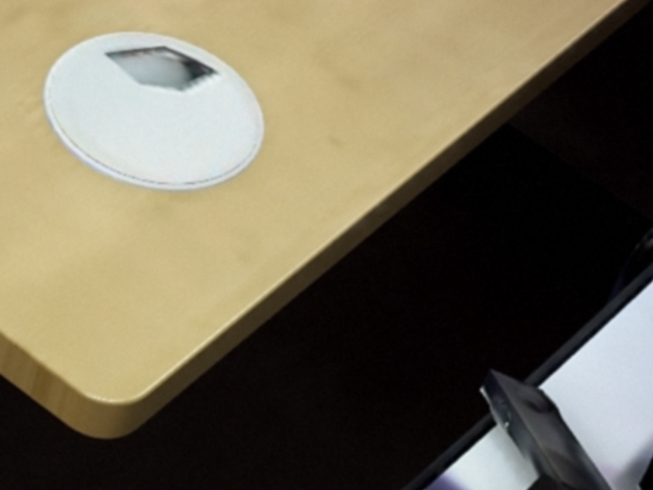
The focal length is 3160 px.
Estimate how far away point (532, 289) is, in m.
2.43
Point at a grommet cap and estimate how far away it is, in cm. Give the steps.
Position in the image: (125, 121)
Endpoints: (53, 75), (255, 142)
Span in pixels = sqrt((255 - 53)^2 + (142 - 75)^2) = 213 px
Actual span: about 8.9 cm
Distance = focal length * actual span / span in pixels = 3160 * 8.9 / 213 = 132.0 cm
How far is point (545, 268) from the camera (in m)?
2.45
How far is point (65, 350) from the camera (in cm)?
121.5
